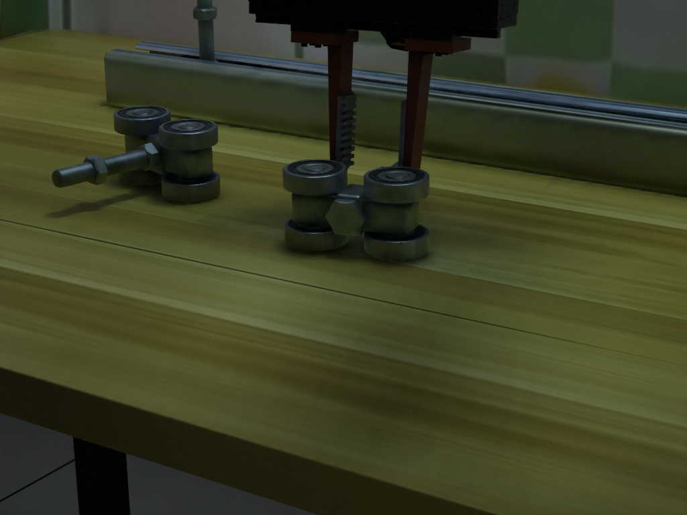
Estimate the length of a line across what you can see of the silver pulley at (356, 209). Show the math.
Real size: about 6.8 cm
Edges: (291, 207), (418, 211)
Size in pixels = sqrt((418 - 291)^2 + (211 - 207)^2) = 127 px
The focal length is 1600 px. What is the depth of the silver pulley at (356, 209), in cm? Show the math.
Depth = focal length * real size / size in pixels = 1600 * 6.8 / 127 = 85.7 cm
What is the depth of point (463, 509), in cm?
58.8
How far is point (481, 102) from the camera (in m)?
0.993
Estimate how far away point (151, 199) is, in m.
0.945
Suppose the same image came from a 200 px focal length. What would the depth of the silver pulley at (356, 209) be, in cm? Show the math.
Depth = focal length * real size / size in pixels = 200 * 6.8 / 127 = 10.7 cm
